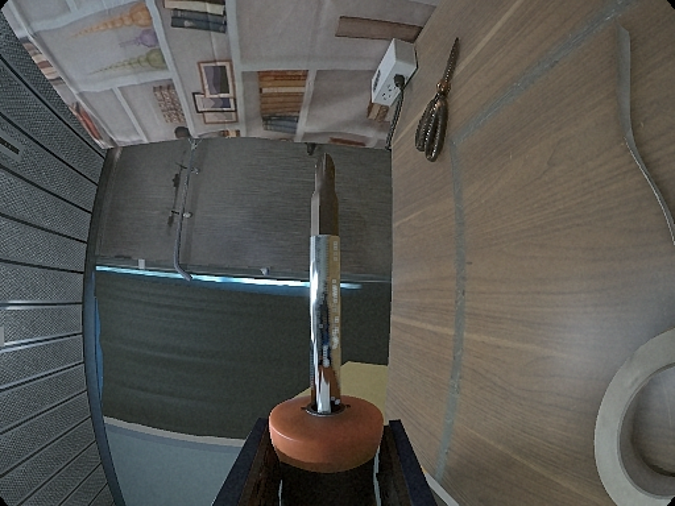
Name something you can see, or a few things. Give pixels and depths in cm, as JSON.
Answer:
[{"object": "white power strip", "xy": [394, 69], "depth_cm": 43.8}, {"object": "scissors", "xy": [438, 113], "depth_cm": 35.9}, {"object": "white masking tape", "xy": [622, 389], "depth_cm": 9.1}]

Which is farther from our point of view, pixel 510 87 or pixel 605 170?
pixel 510 87

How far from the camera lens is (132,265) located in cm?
145.2

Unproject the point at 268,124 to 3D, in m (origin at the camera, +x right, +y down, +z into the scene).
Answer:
(-0.183, -0.339, 0.690)

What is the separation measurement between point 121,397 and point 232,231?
131.6cm

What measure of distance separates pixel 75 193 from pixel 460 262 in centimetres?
198.5

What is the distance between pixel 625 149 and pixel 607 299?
0.340ft

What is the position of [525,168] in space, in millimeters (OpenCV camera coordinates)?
(173, -78, 217)

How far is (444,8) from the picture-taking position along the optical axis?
31.8 cm

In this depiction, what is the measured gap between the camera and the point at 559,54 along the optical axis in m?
0.152

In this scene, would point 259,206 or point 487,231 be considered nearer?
point 487,231

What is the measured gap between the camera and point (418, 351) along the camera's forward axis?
40.2 centimetres

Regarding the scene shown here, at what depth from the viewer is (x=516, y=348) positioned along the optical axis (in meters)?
0.216

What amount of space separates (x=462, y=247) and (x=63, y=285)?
1951 mm

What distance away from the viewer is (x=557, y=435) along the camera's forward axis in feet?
0.479

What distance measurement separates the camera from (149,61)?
1.314 feet

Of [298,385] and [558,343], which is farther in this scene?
[298,385]

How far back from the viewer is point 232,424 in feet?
4.645
